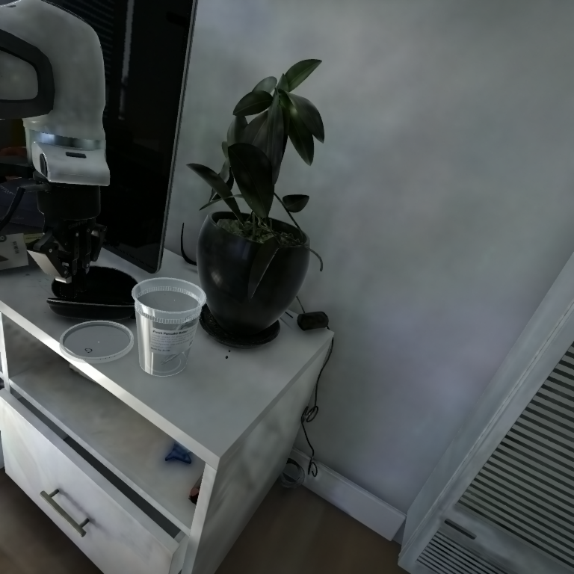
The camera sees the black charger at (307, 318) at a depth of 33.4 in.
The camera sees the potted plant at (250, 279) at a depth of 22.9 in.
The camera sees the clear plastic tub at (157, 334) at a depth of 21.8 in.
The camera sees pixel (11, 112) at a depth of 14.6 in.
The camera sees pixel (167, 137) at a depth of 28.6 in.
